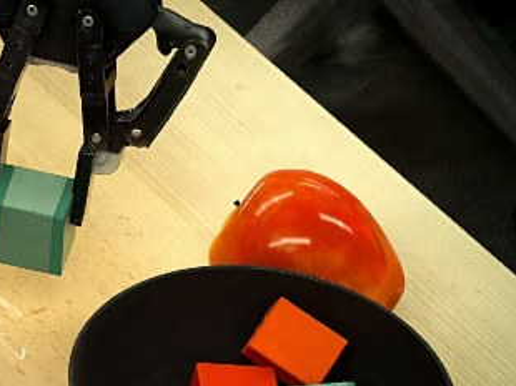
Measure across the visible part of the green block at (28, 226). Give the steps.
True span: about 4.7 cm
Opposite edges: (20, 267), (41, 171)
Apparent span = sqrt((41 - 20)^2 + (267 - 171)^2) = 98 px
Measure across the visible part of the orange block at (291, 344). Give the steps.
True span: about 3.8 cm
Opposite edges: (259, 323), (329, 370)
Apparent span = sqrt((329 - 259)^2 + (370 - 323)^2) = 84 px
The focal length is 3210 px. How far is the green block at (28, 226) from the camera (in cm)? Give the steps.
Depth = focal length * true span / apparent span = 3210 * 4.7 / 98 = 153.9 cm
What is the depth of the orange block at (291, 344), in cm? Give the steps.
Depth = focal length * true span / apparent span = 3210 * 3.8 / 84 = 145.2 cm
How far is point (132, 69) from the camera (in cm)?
168.0
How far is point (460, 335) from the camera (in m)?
1.538
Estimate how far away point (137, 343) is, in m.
1.447
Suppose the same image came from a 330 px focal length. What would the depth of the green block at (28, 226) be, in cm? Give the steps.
Depth = focal length * true span / apparent span = 330 * 4.7 / 98 = 15.8 cm
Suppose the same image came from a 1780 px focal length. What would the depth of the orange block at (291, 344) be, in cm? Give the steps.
Depth = focal length * true span / apparent span = 1780 * 3.8 / 84 = 80.5 cm
